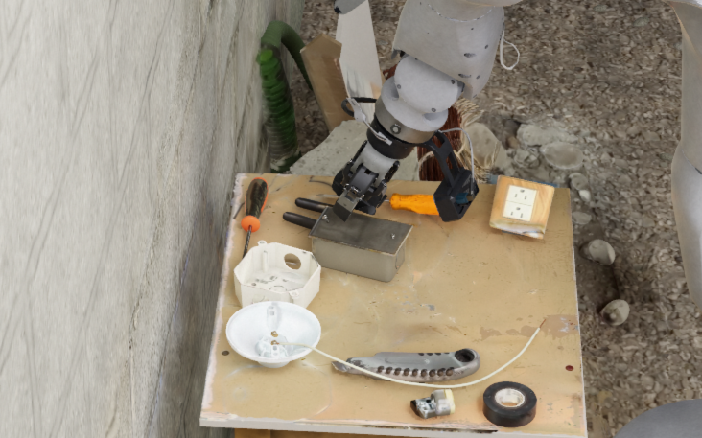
Question: Compare the orange screwdriver near (428, 207) with the surface at (455, 58): which one is closer to the camera?
Answer: the surface at (455, 58)

Question: Next: depth of the surface at (527, 63) minus depth of the metal box near (365, 259).
Answer: around 183 cm

Question: Which has the larger depth value, the surface at (620, 93) or the surface at (316, 261)?
Answer: the surface at (620, 93)

Question: Straight-line distance, the orange screwdriver near (428, 207) to the white octagonal junction box near (269, 265)?
Answer: around 22 cm

